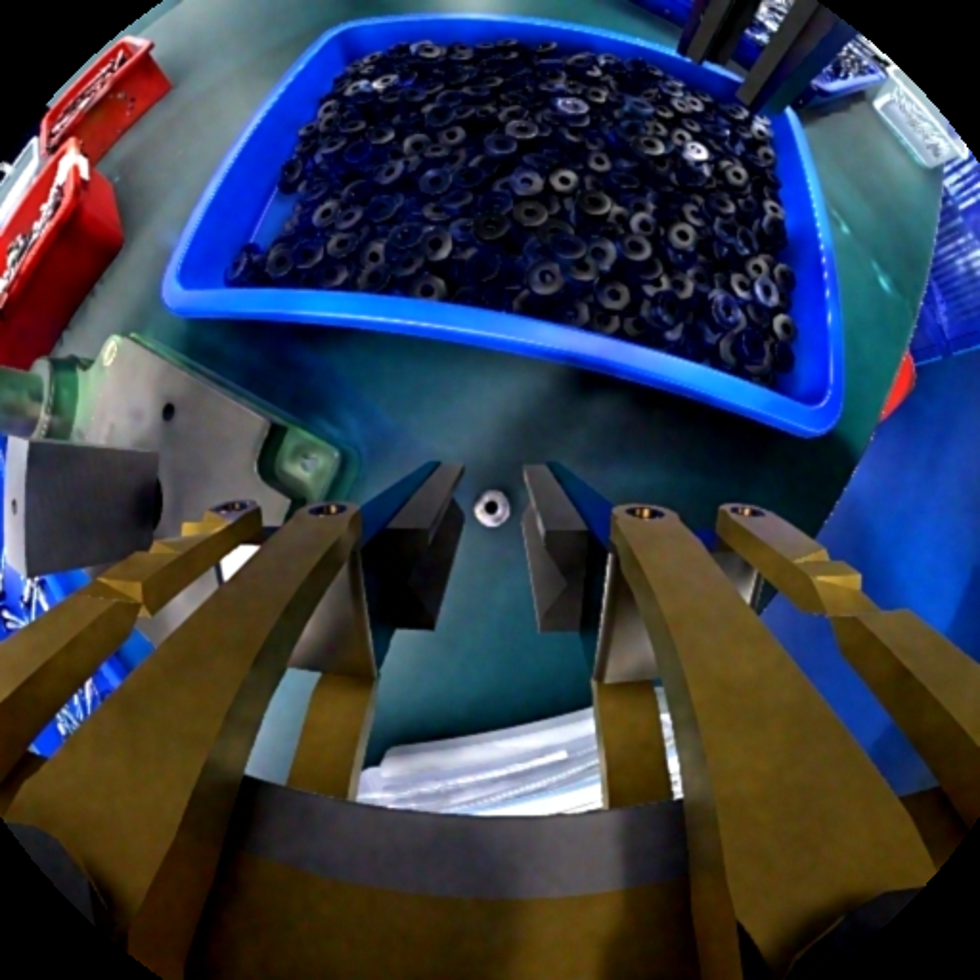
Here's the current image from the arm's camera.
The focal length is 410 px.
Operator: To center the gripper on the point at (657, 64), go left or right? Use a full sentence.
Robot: Relative to the end effector, the point at (657, 64) falls on the right.
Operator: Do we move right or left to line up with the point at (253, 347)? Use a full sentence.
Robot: From the hand's current position, the point at (253, 347) is to the left.
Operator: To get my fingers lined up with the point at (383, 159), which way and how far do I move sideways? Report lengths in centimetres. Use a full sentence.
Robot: The off-center distance of the point at (383, 159) from the gripper centerline is 5.3 centimetres to the left.
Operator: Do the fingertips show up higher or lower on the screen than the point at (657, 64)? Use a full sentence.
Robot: The fingertips are lower in the shot.
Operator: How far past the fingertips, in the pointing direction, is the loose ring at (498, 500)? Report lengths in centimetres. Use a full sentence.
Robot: The forward offset of the loose ring at (498, 500) from the gripper's fingertips along the approach axis is 2.4 centimetres.
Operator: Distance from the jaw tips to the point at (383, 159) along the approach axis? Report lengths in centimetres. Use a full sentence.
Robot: The approach-axis offset between the TCP and the point at (383, 159) is 4.5 centimetres.
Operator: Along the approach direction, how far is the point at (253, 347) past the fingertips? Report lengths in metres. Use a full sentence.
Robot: Depth-wise, along the approach, the point at (253, 347) lies in front of the fingers by 0.044 metres.
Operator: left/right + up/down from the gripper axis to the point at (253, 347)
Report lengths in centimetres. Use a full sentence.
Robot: The alignment correction needed for the point at (253, 347) in the gripper's own frame is 11.6 centimetres to the left and 6.2 centimetres up.
